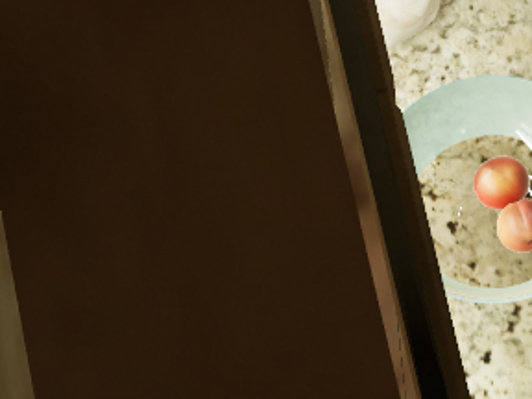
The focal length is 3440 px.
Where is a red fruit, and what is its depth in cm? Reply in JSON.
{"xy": [499, 185], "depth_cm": 411.0}
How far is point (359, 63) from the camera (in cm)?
256.6
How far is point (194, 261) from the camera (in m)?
2.889
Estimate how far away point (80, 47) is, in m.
2.979
